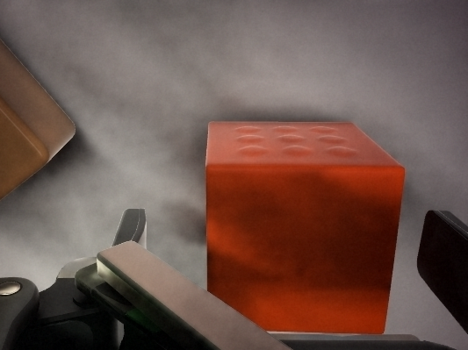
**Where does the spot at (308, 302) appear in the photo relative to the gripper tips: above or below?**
below

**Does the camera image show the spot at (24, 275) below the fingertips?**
yes

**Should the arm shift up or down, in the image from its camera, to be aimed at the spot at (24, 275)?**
down

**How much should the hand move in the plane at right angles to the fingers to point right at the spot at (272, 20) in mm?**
1 millimeter to the left, 62 millimeters up

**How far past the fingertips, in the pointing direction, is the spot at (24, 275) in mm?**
32 millimeters

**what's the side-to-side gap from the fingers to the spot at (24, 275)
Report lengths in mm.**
100 millimeters to the left

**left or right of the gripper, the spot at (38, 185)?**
left

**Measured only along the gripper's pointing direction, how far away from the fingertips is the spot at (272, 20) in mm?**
30 millimeters

